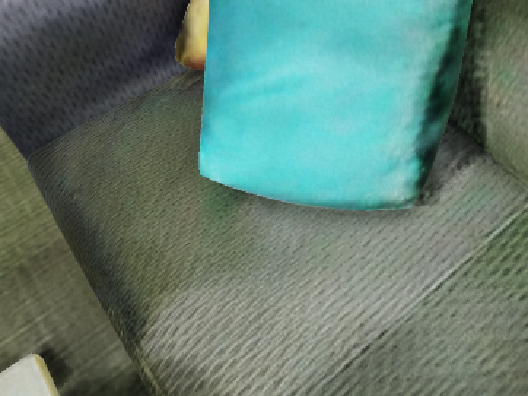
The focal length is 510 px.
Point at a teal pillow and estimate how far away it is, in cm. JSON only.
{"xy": [305, 19], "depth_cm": 53.4}
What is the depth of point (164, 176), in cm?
67.3
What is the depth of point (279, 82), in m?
0.540
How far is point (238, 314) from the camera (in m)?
0.561
